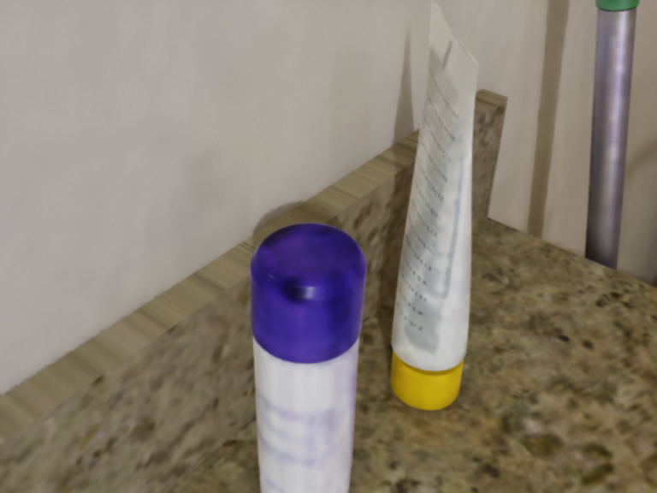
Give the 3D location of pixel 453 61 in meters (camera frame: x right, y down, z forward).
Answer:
(0.041, -0.061, 0.262)

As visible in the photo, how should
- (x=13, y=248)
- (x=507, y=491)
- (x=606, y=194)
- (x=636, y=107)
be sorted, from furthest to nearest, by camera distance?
1. (x=636, y=107)
2. (x=606, y=194)
3. (x=507, y=491)
4. (x=13, y=248)

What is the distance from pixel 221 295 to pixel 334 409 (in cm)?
5.9

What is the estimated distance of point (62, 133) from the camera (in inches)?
8.90

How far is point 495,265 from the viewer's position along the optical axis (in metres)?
0.430

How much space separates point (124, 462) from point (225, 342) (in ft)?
0.182

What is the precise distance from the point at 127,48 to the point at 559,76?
1.152ft

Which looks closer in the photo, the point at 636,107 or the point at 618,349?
the point at 618,349

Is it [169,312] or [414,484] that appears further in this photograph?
[414,484]

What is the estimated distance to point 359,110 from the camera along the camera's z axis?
0.343 metres

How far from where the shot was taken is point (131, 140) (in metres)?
0.248

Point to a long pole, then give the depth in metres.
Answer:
(612, 132), 0.407 metres

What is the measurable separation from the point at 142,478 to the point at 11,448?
0.069 m

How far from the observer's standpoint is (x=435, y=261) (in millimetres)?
295

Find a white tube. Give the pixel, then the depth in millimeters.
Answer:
[438, 315], 309 millimeters

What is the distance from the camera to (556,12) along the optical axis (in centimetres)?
46.9

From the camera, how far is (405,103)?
14.63 inches

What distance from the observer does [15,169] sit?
8.61 inches

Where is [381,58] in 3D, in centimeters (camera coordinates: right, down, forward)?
(2.3, -8.0, 34.1)
